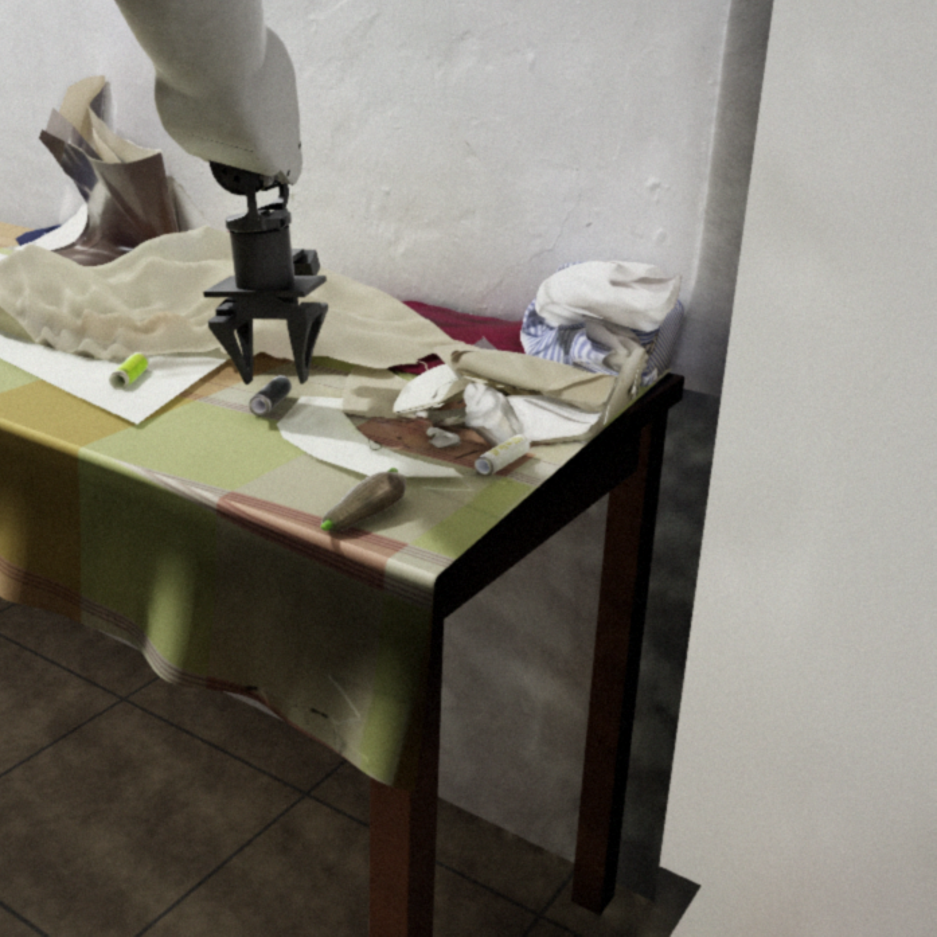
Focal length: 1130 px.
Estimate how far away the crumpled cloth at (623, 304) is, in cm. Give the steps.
Real span ≈ 10.9 cm
Edge pixels: (572, 265), (654, 329)
Span in the image = √((654 − 572)² + (329 − 265)²) = 104 px
Depth = focal length × real span ÷ span in the image = 1130 × 10.9 ÷ 104 = 118.4 cm
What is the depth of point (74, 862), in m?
1.555
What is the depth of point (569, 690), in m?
1.493
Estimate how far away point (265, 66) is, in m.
0.903
